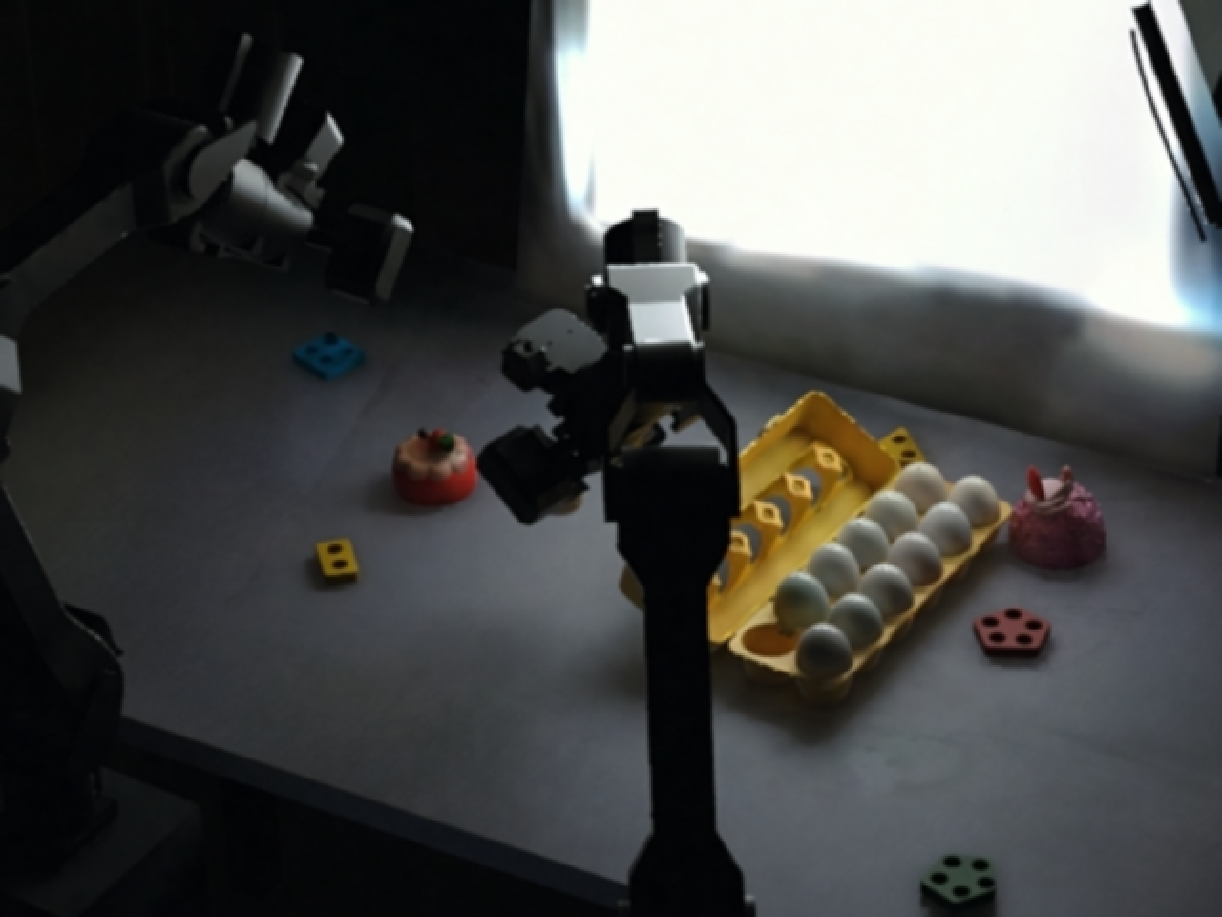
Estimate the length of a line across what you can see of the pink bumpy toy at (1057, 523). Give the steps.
Real span ≈ 7.0 cm
Endpoints: (1057, 477), (1057, 571)
Span in pixels = 571 − 477 = 94 px
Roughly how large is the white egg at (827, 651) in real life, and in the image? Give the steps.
Real span ≈ 3.8 cm
Endpoints: (796, 651), (851, 651)
Span in pixels = 851 − 796 = 55 px
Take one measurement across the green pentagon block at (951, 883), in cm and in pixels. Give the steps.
Real span ≈ 5.1 cm
Endpoints: (920, 883), (996, 883)
Span in pixels = 996 − 920 = 76 px
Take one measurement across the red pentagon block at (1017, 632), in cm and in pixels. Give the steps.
Real span ≈ 5.4 cm
Endpoints: (973, 632), (1049, 632)
Span in pixels = 1049 − 973 = 76 px
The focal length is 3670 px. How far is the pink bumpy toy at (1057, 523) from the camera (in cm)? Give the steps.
Distance from the camera = focal length × real span / span in pixels = 3670 × 7.0 / 94 = 273.3 cm
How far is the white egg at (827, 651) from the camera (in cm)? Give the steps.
Distance from the camera = focal length × real span / span in pixels = 3670 × 3.8 / 55 = 253.6 cm
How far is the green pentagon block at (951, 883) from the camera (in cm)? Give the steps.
Distance from the camera = focal length × real span / span in pixels = 3670 × 5.1 / 76 = 246.3 cm
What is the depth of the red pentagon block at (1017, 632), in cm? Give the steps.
Distance from the camera = focal length × real span / span in pixels = 3670 × 5.4 / 76 = 260.8 cm
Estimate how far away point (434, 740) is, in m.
2.56
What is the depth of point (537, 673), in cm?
261.9
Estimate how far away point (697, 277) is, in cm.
242.3
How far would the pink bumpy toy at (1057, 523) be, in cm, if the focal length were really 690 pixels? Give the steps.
Distance from the camera = focal length × real span / span in pixels = 690 × 7.0 / 94 = 51.4 cm
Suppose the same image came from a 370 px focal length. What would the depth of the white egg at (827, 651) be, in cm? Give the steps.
Distance from the camera = focal length × real span / span in pixels = 370 × 3.8 / 55 = 25.6 cm
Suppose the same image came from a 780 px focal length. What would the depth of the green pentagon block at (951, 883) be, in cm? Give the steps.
Distance from the camera = focal length × real span / span in pixels = 780 × 5.1 / 76 = 52.3 cm
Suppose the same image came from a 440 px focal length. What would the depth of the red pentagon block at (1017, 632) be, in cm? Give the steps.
Distance from the camera = focal length × real span / span in pixels = 440 × 5.4 / 76 = 31.3 cm
